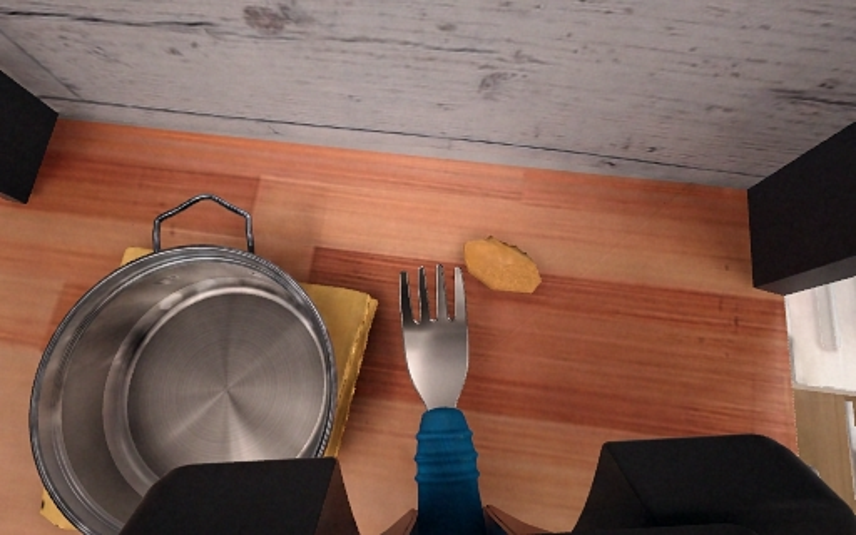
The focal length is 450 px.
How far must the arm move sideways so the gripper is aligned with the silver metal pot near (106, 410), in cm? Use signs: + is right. -12.7
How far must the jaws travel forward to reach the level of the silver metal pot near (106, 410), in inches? 1.3
